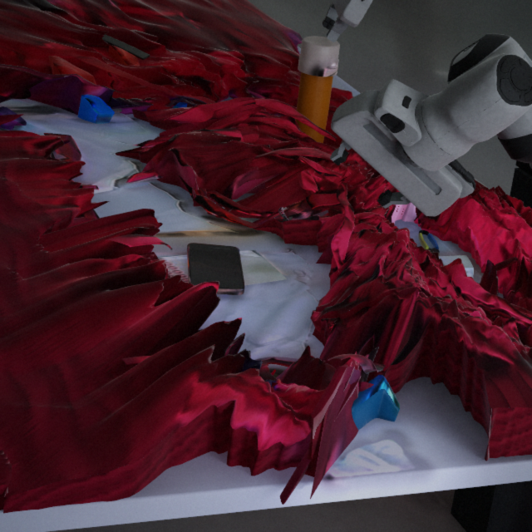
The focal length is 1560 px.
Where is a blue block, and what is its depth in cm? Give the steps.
Position in the image: (96, 114)
Edges: (79, 104), (112, 115)
Size in the image = √((112 - 79)² + (115 - 104)²) = 35 px
Actual size ≈ 6.5 cm
Distance from the camera = focal length · actual size / size in the image = 1560 · 6.5 / 35 = 289.7 cm
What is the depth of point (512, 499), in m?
3.04
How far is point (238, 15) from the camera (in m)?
3.57
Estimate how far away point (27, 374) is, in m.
1.84
